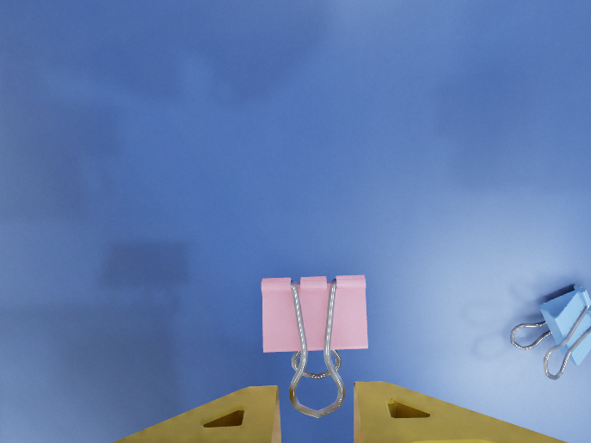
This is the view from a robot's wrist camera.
Prompt: Is the blue binder clip near (569, 328) left or right of the gripper, and by how much in millimetres?
Response: 53 mm right

Prompt: how far forward must the claw go to be level with the blue binder clip near (569, 328)
(Unit: millimetres)
Response: 37 mm

